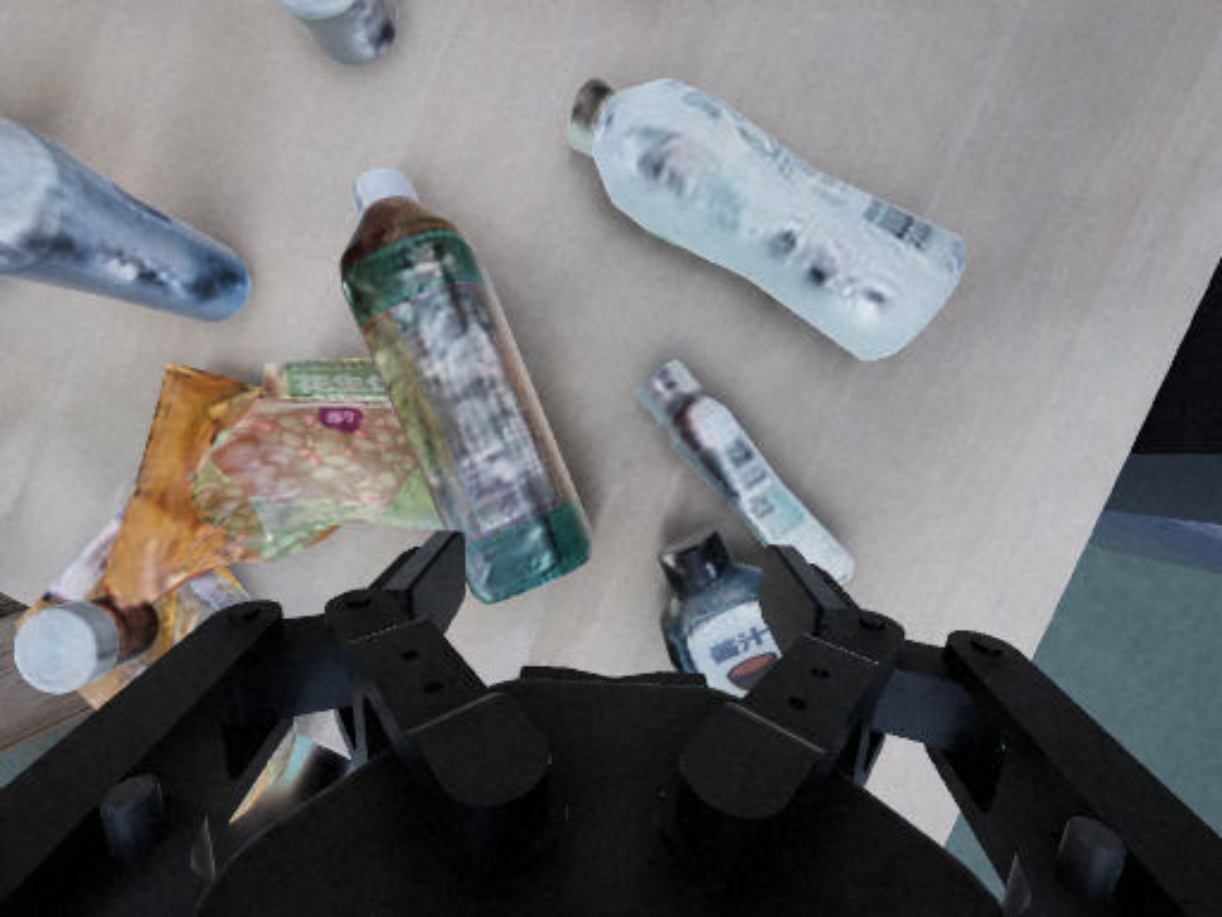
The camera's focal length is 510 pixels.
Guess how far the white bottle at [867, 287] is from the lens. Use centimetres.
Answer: Approximately 22.1 centimetres.
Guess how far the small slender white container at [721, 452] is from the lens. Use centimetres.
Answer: Approximately 25.4 centimetres.
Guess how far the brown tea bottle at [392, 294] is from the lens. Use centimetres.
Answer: Approximately 22.3 centimetres.
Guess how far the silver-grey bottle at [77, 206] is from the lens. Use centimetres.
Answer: Approximately 19.5 centimetres.
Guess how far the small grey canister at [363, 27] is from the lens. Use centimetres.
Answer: Approximately 26.5 centimetres.
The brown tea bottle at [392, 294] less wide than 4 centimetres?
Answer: No
